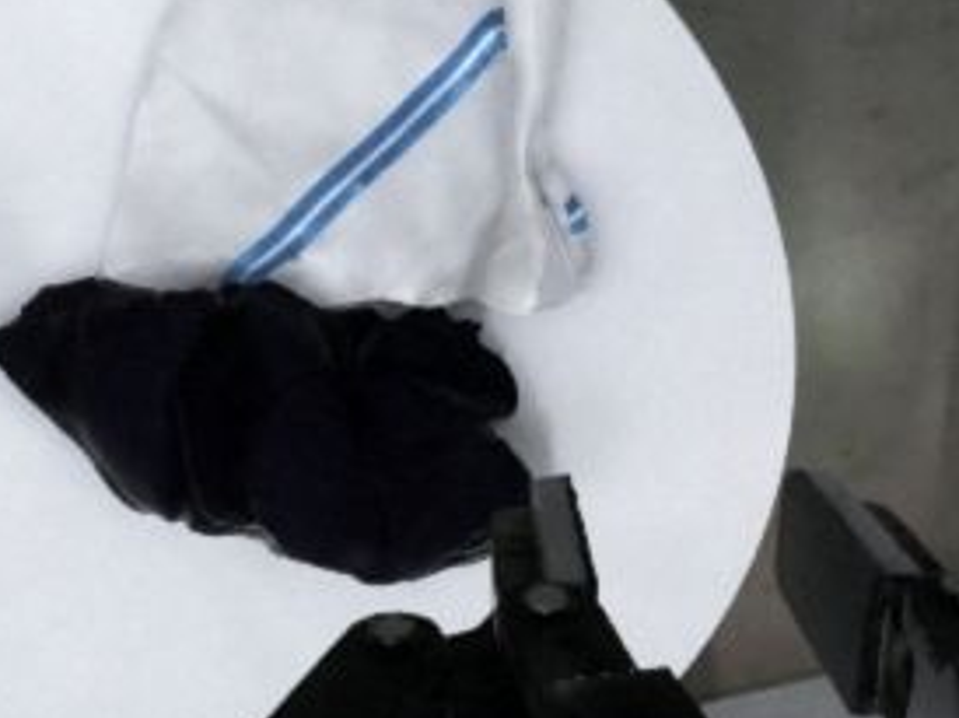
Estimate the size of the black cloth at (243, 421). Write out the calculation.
Physical size: about 31.3 cm
Opposite edges: (17, 388), (524, 462)
Apparent size = sqrt((524 - 17)^2 + (462 - 388)^2) = 512 px
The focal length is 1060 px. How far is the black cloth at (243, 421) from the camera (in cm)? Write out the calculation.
Distance = focal length * physical size / apparent size = 1060 * 31.3 / 512 = 64.8 cm
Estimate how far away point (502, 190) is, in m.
0.632
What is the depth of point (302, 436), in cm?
60.0
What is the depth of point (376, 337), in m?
0.631
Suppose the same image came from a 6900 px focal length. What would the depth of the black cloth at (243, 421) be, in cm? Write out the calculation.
Distance = focal length * physical size / apparent size = 6900 * 31.3 / 512 = 421.8 cm
